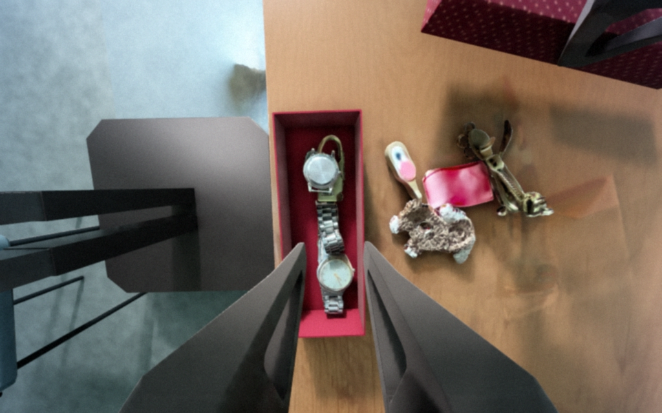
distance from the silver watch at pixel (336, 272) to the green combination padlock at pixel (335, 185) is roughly 78 mm
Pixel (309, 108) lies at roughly 169 mm from the camera.
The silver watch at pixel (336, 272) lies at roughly 174 mm from the camera.
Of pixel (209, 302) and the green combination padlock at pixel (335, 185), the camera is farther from pixel (209, 302).
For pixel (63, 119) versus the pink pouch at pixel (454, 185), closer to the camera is the pink pouch at pixel (454, 185).
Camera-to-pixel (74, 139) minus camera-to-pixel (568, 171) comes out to 699 mm.
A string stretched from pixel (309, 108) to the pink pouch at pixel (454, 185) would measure 145 mm.
